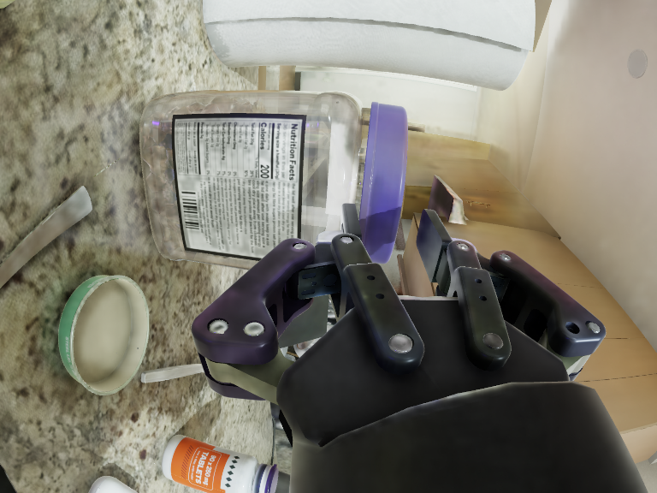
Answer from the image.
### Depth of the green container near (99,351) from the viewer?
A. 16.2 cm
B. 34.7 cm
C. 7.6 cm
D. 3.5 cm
A

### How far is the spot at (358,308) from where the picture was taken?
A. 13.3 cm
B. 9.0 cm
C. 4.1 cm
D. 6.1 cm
B

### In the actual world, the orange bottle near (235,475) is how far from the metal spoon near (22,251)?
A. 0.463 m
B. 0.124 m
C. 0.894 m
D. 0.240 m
D

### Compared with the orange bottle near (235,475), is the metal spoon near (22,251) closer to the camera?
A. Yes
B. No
A

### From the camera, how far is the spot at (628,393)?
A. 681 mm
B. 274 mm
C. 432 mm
A

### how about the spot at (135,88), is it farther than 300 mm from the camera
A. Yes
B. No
B

